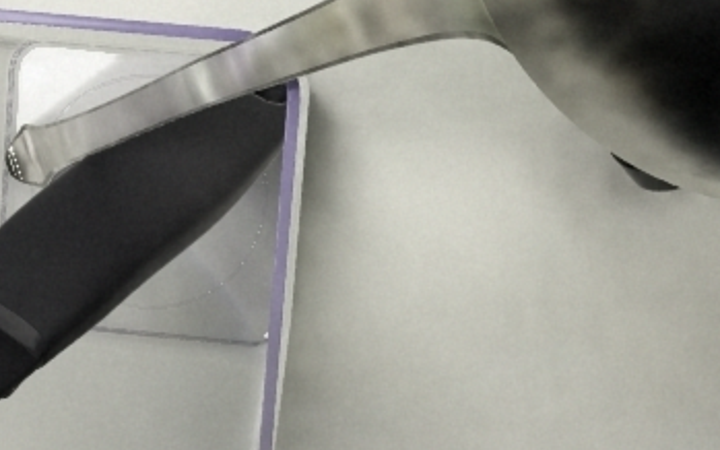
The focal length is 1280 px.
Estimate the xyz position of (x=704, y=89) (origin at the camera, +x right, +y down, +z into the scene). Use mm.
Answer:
(38, -15, 143)

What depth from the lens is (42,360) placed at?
0.284 m

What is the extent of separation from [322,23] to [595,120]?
0.058 meters

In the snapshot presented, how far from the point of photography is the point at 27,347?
11.10 inches

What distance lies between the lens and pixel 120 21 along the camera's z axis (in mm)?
233

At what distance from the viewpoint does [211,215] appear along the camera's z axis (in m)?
0.330

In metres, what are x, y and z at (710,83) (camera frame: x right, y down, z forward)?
(0.038, -0.016, 0.142)

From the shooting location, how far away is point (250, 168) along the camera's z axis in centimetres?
34.7

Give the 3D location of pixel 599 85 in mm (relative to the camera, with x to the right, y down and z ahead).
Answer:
(28, -16, 150)

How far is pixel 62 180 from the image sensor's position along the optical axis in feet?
1.024

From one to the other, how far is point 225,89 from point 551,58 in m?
0.100

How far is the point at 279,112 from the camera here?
1.218 feet

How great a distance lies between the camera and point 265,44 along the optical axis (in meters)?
0.220

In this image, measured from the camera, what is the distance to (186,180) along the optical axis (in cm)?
32.6
